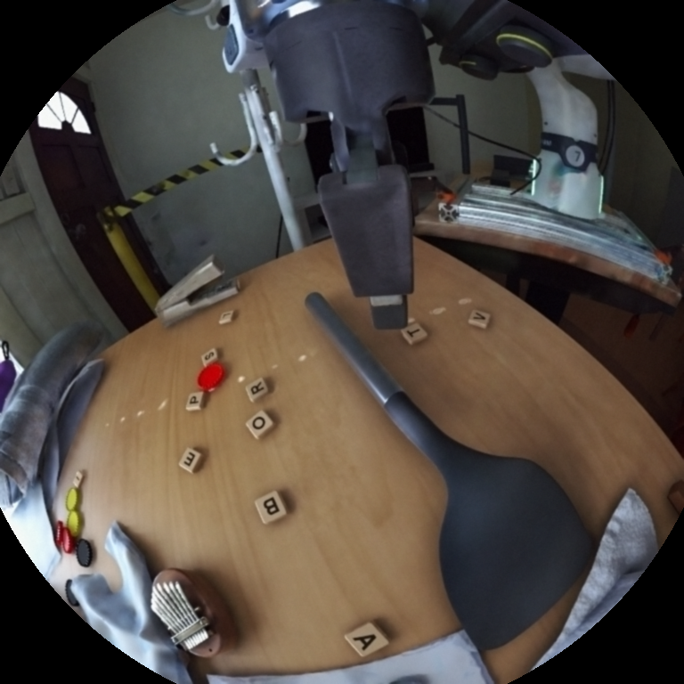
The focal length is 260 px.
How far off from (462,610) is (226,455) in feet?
0.627

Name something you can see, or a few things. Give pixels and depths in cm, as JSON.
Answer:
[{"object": "thumb piano", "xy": [193, 598], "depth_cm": 8.6}, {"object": "coat stand", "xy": [260, 107], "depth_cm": 39.4}, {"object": "letter tile", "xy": [370, 637], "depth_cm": 7.4}, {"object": "dark grey spatula", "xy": [513, 579], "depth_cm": 7.3}, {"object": "barrier", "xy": [159, 189], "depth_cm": 72.5}]

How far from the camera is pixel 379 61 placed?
0.175 feet

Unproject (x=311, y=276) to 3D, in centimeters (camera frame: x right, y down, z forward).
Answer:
(-4.2, -8.9, 34.7)

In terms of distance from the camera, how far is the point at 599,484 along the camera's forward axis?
0.318 feet

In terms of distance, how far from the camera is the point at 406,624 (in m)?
0.079

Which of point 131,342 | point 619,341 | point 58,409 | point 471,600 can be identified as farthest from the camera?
point 619,341

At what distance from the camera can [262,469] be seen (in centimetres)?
16.8

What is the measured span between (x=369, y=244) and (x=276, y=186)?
611mm

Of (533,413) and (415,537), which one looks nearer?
(415,537)

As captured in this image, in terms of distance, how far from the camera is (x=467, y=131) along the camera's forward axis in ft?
0.820

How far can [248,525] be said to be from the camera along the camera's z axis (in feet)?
0.452

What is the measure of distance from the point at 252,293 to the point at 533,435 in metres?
0.359

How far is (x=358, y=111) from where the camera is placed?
69mm

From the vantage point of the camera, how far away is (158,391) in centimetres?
24.7

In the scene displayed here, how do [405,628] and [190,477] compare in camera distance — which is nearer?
[405,628]

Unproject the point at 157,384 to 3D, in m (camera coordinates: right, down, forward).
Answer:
(-0.221, 0.050, 0.256)

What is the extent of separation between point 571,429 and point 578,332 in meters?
1.426
